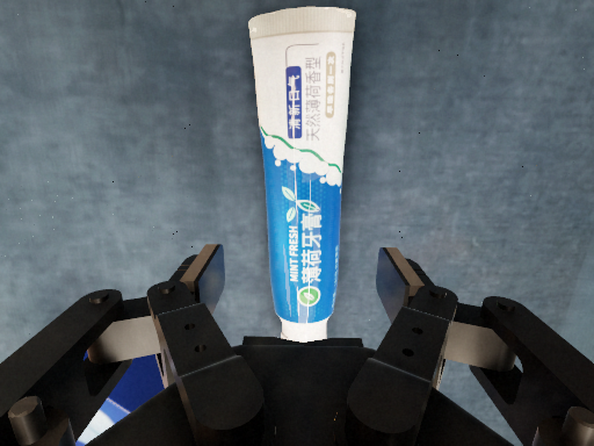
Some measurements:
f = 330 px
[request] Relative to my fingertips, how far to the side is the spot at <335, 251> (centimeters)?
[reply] right 2.0 centimeters
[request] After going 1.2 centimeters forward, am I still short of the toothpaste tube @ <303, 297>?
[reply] yes
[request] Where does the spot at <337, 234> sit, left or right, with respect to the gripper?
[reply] right
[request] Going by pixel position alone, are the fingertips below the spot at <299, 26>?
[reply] yes
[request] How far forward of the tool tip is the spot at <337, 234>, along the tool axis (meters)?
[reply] 0.037 meters
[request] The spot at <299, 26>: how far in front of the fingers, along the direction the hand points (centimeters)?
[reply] 5.7 centimeters
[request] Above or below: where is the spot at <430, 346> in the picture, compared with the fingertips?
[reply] below
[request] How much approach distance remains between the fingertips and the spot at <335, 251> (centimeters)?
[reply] 3.5 centimeters
